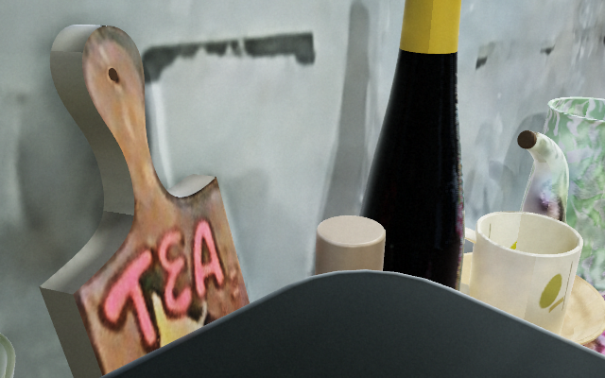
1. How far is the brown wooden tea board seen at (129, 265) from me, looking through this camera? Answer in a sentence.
Relative to the camera, the brown wooden tea board seen at (129, 265) sits at a depth of 27.6 cm.
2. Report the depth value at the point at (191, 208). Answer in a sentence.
The distance between the lens and the point at (191, 208) is 32.6 cm.
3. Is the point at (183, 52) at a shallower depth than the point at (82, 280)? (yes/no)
No.
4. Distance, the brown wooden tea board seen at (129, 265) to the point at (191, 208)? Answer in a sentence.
The direct distance between the brown wooden tea board seen at (129, 265) and the point at (191, 208) works out to 5.9 cm.
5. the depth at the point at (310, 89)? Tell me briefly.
The point at (310, 89) sits 40.0 cm from the camera.
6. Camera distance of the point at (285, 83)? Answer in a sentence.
The photo places the point at (285, 83) at a depth of 38.3 cm.
